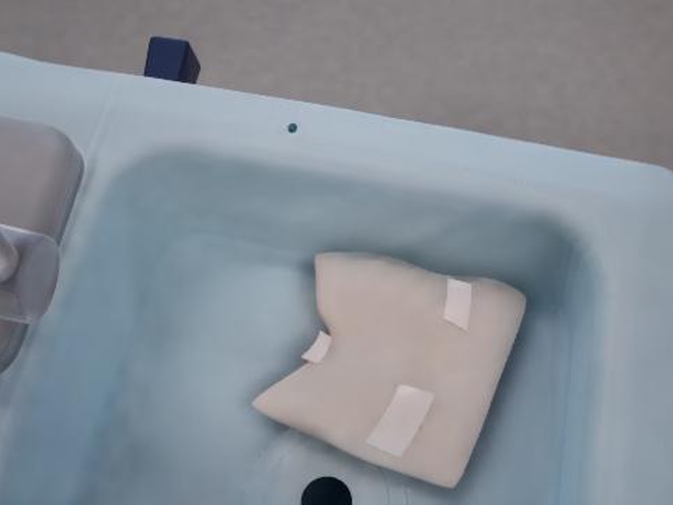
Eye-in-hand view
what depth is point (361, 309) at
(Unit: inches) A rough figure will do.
12 in
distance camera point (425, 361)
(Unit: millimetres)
297 mm
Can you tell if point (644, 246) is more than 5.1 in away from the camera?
yes
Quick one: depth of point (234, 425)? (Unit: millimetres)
304 mm
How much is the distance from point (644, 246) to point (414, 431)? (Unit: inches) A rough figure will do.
4 in
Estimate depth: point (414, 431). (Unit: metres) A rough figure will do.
0.28 m
